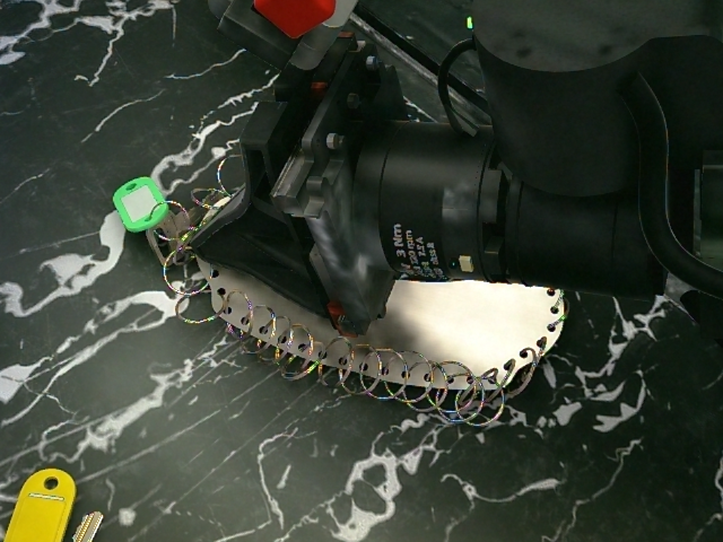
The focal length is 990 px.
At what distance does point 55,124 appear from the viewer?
50.2 cm

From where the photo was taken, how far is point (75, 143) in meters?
0.496

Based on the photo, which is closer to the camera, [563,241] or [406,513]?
[563,241]

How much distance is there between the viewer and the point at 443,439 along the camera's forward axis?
1.407ft

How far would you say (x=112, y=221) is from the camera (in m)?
0.472

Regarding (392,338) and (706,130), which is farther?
(392,338)

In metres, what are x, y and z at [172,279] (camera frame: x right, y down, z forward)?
(-0.088, 0.004, 0.458)

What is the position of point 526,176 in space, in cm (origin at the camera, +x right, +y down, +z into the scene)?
(5.1, -2.9, 30.5)

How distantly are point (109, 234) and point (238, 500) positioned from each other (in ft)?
0.480

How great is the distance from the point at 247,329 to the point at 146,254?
64 millimetres

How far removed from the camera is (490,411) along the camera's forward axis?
439mm

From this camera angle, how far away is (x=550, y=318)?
45.3 cm

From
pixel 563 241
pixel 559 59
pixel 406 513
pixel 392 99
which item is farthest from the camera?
pixel 406 513

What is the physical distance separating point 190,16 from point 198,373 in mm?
226

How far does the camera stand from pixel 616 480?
1.403ft

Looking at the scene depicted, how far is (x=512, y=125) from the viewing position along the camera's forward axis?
290 mm

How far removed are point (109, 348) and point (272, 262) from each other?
82 millimetres
